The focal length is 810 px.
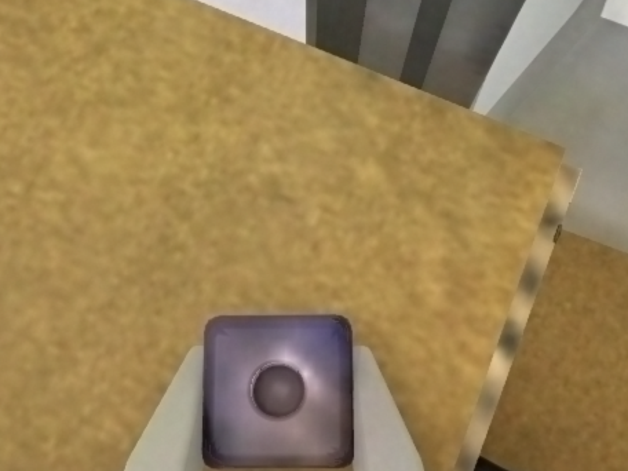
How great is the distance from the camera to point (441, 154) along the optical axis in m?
0.274

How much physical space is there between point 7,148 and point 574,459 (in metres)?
0.357

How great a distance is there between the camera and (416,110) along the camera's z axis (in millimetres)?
277

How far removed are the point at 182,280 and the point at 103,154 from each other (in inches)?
2.00

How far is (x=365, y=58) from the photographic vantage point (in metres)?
0.347

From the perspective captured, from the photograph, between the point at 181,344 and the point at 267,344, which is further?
the point at 181,344

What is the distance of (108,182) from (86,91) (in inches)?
1.33

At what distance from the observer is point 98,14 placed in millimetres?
283

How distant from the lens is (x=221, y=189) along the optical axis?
0.270m

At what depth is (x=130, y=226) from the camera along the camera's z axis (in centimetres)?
26.6

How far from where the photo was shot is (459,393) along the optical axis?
0.257 metres

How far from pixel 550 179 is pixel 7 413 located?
190 mm

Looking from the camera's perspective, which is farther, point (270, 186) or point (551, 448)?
point (551, 448)

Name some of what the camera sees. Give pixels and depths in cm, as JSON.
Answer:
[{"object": "purple block", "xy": [271, 416], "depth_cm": 18.1}]

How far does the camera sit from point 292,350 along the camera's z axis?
0.604 ft

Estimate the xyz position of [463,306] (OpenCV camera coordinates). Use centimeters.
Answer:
(4.8, 2.3, 26.3)

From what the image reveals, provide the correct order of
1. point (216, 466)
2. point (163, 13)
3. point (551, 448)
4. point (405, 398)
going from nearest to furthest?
1. point (216, 466)
2. point (405, 398)
3. point (163, 13)
4. point (551, 448)

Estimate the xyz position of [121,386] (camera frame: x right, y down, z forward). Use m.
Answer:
(-0.060, 0.047, 0.255)
